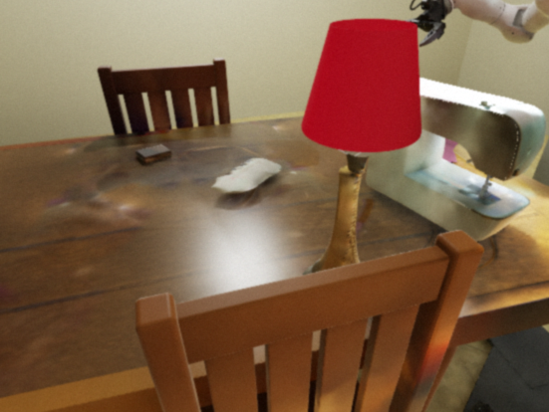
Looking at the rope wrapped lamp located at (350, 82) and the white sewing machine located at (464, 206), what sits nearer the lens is the rope wrapped lamp.
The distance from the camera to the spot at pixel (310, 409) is 89.4 cm.
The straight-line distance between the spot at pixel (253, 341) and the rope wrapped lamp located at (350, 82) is 33.7 cm.
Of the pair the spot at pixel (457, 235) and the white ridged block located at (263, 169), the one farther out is the white ridged block located at (263, 169).
